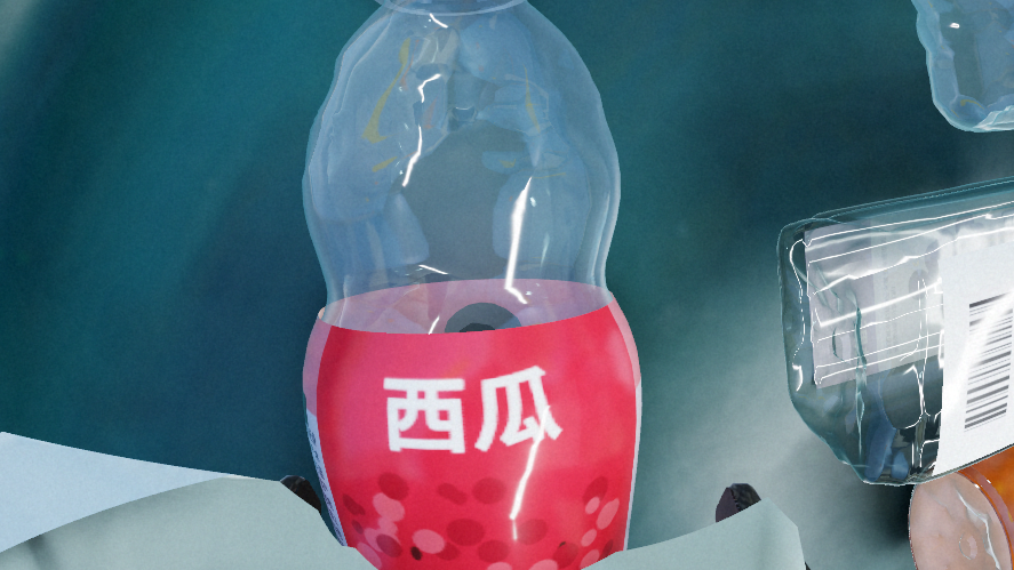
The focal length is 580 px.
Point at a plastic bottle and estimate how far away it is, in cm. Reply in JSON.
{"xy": [455, 112], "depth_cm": 8.1}
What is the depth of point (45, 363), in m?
0.144
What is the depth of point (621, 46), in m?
0.134
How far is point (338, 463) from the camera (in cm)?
8.8
